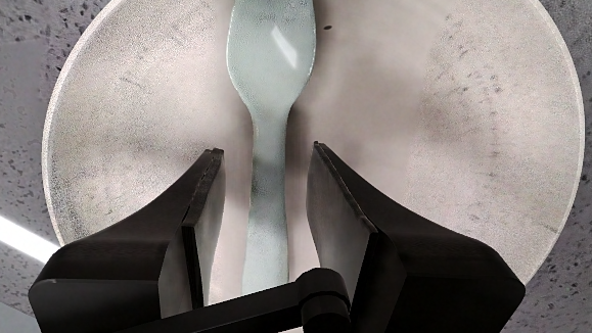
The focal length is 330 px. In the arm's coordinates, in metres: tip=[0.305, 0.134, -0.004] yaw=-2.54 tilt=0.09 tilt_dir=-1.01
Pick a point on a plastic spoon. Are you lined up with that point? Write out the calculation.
Plastic spoon: pixel (280, 76)
Where the gripper would land: (267, 173)
Gap right in the image ≈ 0.004 m
Gap up in the image ≈ 0.038 m
Image right, in the arm's axes = (cos(yaw), sin(yaw)) = (cos(-2.54), sin(-2.54)) = (-0.824, -0.566)
Image up, in the arm's axes = (-sin(yaw), cos(yaw)) = (0.566, -0.824)
Move = gap right × image right + gap up × image up = 0.004 × (-0.824, -0.566) + 0.038 × (0.566, -0.824) = (0.018, -0.034) m
New position = tip + move = (0.305, 0.134) + (0.018, -0.034) = (0.323, 0.100) m
Distance to move = √(0.018² + (-0.034)²) = 0.038 m
Lined up (within 0.02 m)? 0.038 ≥ 0.02, so no
